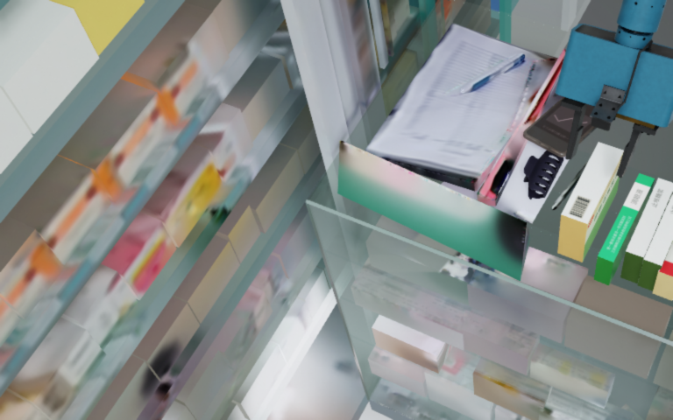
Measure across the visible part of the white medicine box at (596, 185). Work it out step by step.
Real size: about 16.4 cm
Edges: (563, 255), (616, 147)
Size in the image = sqrt((616 - 563)^2 + (255 - 147)^2) = 120 px
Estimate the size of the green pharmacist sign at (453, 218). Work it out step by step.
Real size: about 30.6 cm
Edges: (339, 163), (526, 253)
Size in the image = sqrt((526 - 339)^2 + (253 - 163)^2) = 208 px
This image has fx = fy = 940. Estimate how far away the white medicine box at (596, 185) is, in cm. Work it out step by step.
Distance = focal length * real size / size in the image = 940 * 16.4 / 120 = 128.5 cm
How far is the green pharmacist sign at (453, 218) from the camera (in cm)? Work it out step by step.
Distance = focal length * real size / size in the image = 940 * 30.6 / 208 = 138.3 cm
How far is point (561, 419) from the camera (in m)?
1.596
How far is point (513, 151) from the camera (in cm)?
139.6
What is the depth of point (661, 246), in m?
1.218
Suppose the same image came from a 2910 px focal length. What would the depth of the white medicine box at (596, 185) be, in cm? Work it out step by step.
Distance = focal length * real size / size in the image = 2910 * 16.4 / 120 = 397.7 cm
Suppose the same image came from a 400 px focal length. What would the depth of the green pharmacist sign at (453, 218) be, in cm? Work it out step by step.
Distance = focal length * real size / size in the image = 400 * 30.6 / 208 = 58.8 cm
